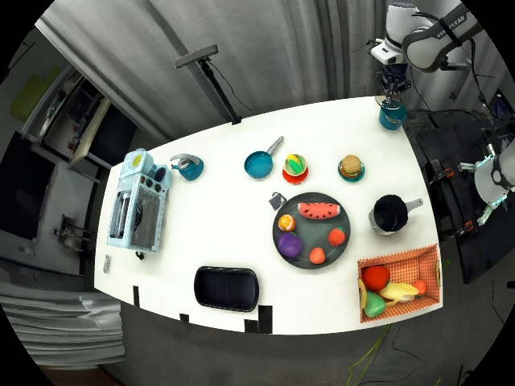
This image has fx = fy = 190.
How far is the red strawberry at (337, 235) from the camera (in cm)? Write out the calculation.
Physical size ≈ 6.1 cm
Edges: (329, 244), (344, 229)
Apparent size = √((344 − 329)² + (244 − 229)²) = 21 px
Depth = focal length × physical size ÷ apparent size = 190 × 6.1 ÷ 21 = 55.2 cm
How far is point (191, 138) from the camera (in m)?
0.959
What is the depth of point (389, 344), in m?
0.832
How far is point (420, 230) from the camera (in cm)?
47.7
